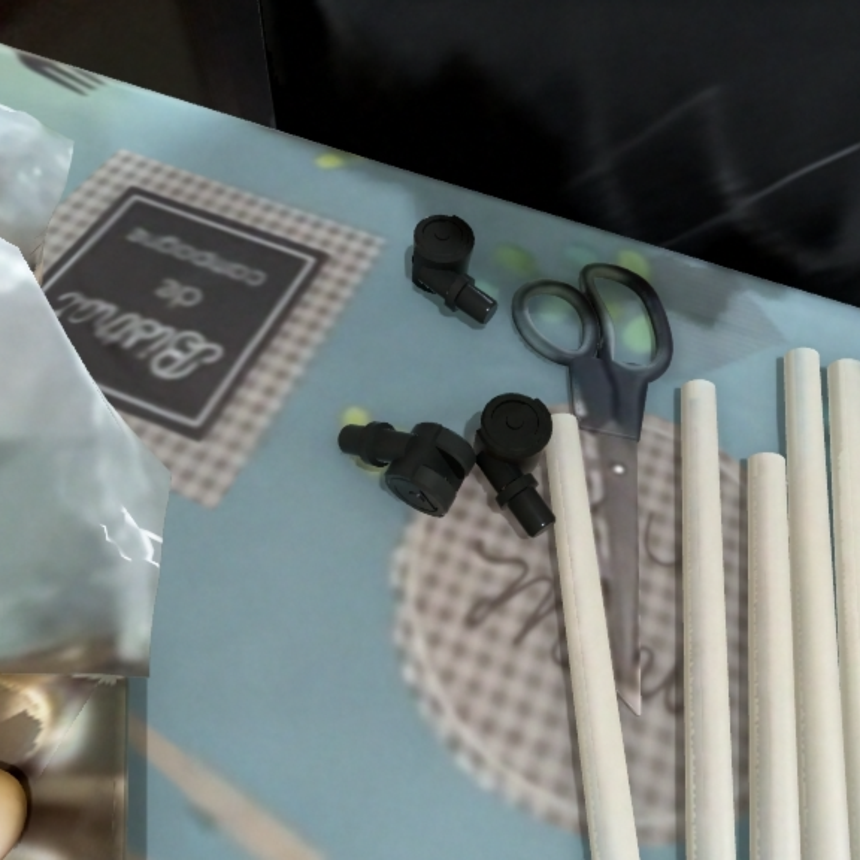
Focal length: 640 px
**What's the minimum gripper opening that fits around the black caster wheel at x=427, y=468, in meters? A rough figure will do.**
0.03m

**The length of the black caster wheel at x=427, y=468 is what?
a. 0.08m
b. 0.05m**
b.

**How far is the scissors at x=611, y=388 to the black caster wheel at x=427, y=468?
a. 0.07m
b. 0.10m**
b.

